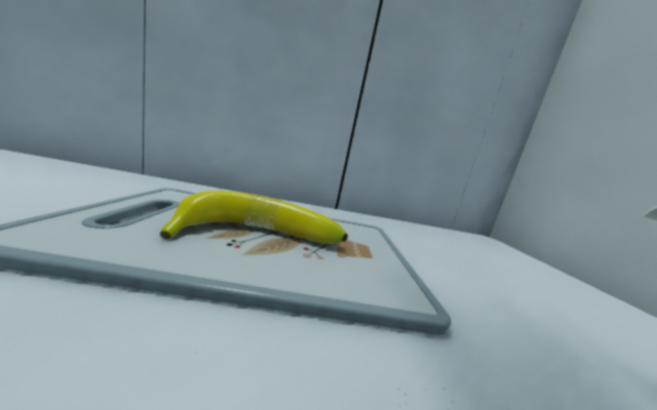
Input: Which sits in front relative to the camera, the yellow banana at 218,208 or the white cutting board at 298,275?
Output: The white cutting board.
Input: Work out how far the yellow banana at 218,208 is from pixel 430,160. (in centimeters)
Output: 46.4 cm.
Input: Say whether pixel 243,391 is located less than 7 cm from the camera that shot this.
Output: Nope.
